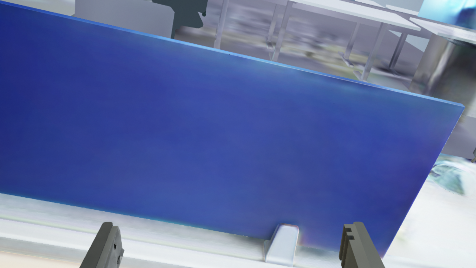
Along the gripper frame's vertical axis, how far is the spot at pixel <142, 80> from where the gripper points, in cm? 9.5 cm down.
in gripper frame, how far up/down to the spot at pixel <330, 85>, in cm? 10.2 cm down.
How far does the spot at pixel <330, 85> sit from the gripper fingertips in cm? 43.6 cm.
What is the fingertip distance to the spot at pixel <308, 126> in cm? 44.9 cm.
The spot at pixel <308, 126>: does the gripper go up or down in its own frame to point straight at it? Down.
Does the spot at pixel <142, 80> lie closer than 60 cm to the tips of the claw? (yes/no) Yes.
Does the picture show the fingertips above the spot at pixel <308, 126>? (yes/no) No.
